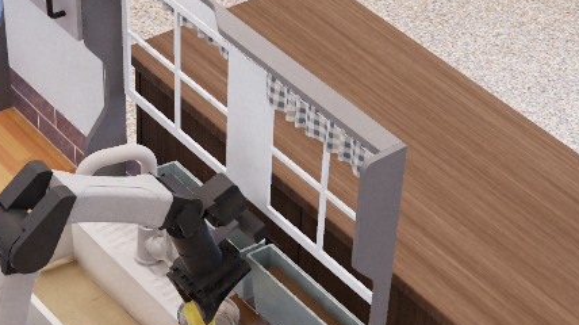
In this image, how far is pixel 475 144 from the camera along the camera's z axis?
2.56m

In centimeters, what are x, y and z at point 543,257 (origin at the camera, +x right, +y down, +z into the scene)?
(40.1, 15.1, 233.7)

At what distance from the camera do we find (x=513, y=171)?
2505 millimetres

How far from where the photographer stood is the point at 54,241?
1.96 metres

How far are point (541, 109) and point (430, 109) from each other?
123.5cm

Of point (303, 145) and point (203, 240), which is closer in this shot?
point (203, 240)

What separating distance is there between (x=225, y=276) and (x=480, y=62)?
1862 mm

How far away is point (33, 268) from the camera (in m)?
1.96

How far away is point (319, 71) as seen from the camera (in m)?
2.71

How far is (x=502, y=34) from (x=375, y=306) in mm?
2101

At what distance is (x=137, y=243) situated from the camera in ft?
8.17

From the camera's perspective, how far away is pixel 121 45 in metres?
2.45

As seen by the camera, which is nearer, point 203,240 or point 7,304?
point 7,304

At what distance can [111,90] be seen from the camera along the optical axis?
2.49 metres

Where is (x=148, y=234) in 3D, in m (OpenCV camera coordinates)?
(-0.234, 0.120, 2.464)

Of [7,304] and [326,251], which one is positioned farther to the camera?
[326,251]

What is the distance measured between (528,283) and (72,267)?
828mm
